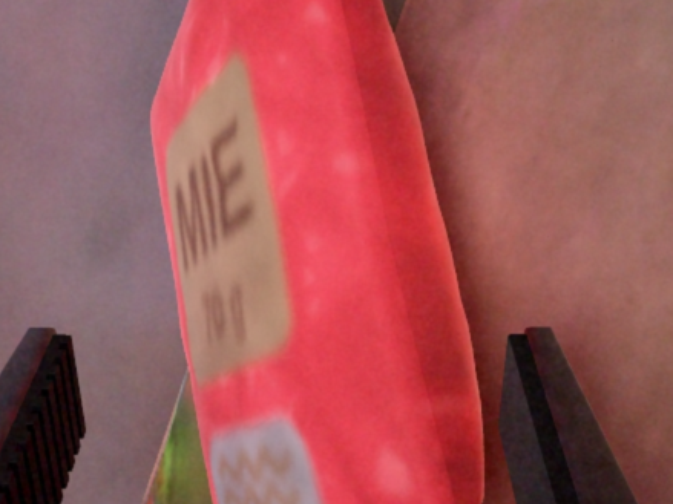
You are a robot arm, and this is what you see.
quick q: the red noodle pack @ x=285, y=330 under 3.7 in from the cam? No
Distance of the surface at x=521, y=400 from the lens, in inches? The depth of the surface at x=521, y=400 is 5.9 in.
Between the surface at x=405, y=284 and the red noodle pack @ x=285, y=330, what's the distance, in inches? In the real scene, the surface at x=405, y=284 and the red noodle pack @ x=285, y=330 are separated by 1.0 in, point to point.
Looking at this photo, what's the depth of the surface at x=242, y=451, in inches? The camera sees the surface at x=242, y=451 at a depth of 8.3 in.
